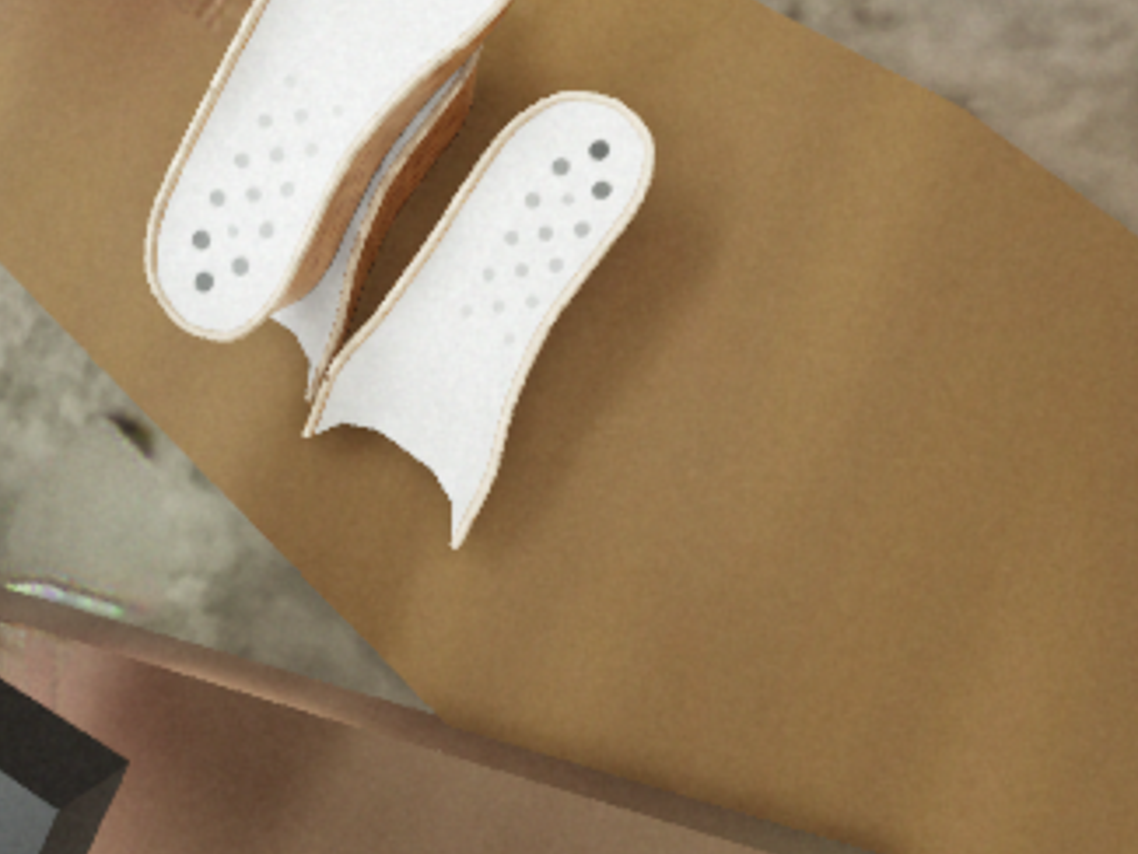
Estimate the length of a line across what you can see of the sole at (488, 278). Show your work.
Actual size ≈ 15.4 cm
Edges: (402, 444), (587, 91)
Apparent size = √((587 − 402)² + (444 − 91)²) = 399 px
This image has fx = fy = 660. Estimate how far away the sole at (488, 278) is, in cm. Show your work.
Distance = focal length × actual size / apparent size = 660 × 15.4 / 399 = 25.5 cm
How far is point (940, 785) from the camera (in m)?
0.24
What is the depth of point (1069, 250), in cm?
25.6
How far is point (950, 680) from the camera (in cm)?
24.1
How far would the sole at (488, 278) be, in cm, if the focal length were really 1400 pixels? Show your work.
Distance = focal length × actual size / apparent size = 1400 × 15.4 / 399 = 54.0 cm
